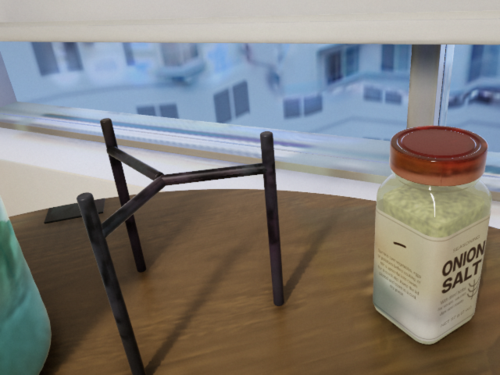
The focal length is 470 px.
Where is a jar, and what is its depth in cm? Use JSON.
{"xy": [438, 301], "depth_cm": 23.4}
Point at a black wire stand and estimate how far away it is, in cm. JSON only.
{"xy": [124, 328], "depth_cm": 22.6}
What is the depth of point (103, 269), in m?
0.210
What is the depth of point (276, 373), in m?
0.244
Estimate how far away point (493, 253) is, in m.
0.315
